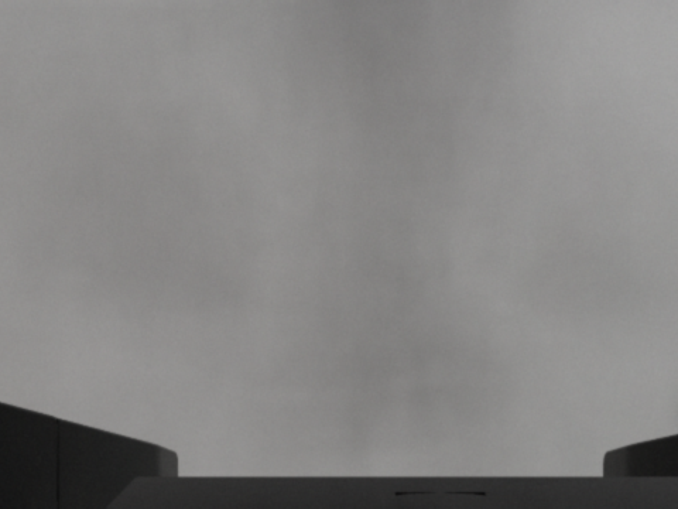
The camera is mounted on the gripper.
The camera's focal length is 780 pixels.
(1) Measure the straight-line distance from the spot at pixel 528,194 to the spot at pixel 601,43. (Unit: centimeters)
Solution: ~5.3 cm.
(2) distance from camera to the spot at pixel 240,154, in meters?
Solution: ~0.258 m.
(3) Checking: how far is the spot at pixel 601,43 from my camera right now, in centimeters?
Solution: ~24.8 cm.
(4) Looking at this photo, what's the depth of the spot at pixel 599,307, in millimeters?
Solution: ~262 mm.
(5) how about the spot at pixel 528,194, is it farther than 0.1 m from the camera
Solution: Yes.
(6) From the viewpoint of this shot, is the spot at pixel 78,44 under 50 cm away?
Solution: Yes.
